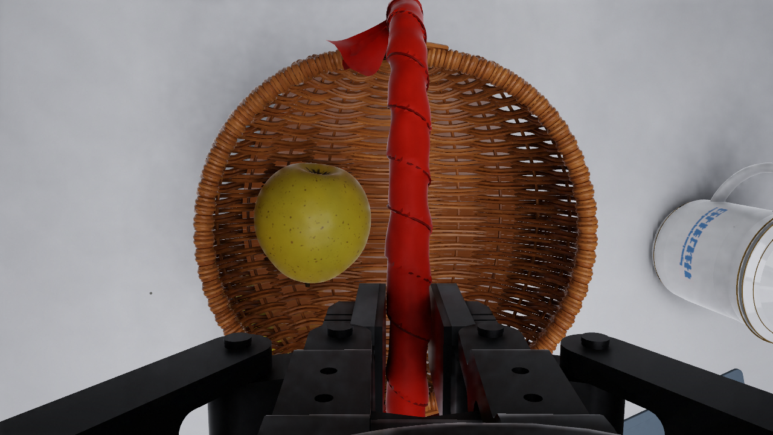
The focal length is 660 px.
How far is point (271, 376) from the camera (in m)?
0.117
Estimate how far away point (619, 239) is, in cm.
50.3
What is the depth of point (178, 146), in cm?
40.5
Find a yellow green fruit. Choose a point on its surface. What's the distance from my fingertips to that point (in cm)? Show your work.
Where the fingertips would meet: at (408, 330), depth ≈ 16.3 cm
Yellow green fruit: at (321, 223), depth ≈ 30.7 cm
Ahead = object depth - fingertip depth = 30.7 - 16.3 = 14.4 cm
Right of the fingertips ≈ -3.6 cm
Down from the fingertips ≈ -2.5 cm
Distance = √(ahead² + right² + down²) = √(14.4² + (-3.6)² + (-2.5)²) = 15.1 cm
